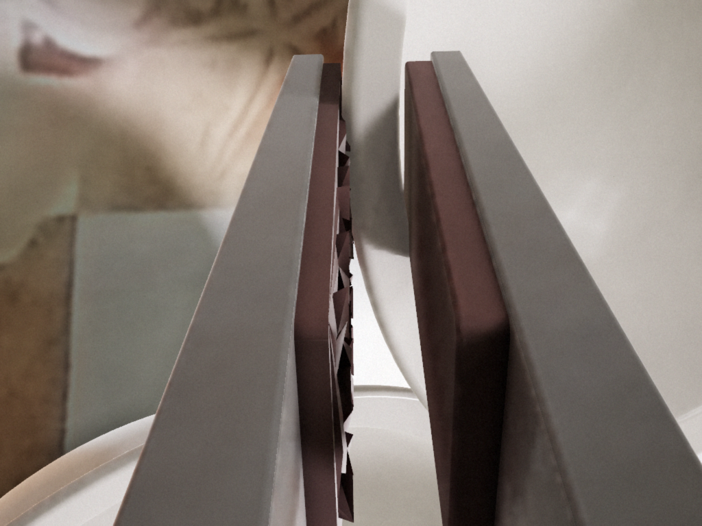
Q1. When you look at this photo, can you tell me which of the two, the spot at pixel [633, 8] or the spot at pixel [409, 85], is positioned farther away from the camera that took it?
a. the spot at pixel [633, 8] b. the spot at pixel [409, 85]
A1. a

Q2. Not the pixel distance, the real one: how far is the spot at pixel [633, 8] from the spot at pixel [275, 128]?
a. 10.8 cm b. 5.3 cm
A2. a

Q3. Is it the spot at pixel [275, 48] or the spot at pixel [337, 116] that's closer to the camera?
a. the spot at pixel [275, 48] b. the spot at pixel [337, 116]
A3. b

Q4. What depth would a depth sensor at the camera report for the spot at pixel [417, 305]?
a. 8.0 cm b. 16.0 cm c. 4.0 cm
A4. a

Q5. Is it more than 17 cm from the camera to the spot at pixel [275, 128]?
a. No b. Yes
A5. a

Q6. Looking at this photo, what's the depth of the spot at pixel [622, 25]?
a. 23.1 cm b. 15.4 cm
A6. b

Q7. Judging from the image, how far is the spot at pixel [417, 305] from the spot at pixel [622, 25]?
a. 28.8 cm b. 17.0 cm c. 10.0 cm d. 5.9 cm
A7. c

